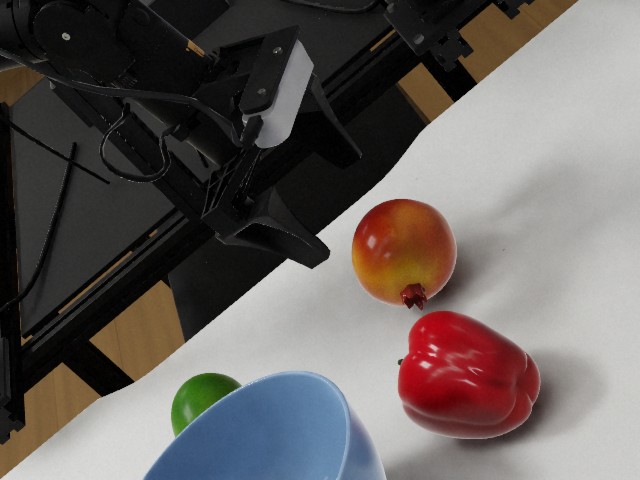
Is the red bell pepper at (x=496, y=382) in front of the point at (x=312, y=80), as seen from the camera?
yes
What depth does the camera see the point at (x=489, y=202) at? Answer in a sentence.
It's about 1129mm away.
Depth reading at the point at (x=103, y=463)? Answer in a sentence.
The camera is 1240mm from the point at (x=103, y=463).
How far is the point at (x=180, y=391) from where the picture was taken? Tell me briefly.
Looks like 1090mm.
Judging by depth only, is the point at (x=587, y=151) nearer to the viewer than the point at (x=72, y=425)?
yes
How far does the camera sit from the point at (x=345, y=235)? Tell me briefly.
Roughly 1239mm from the viewpoint.
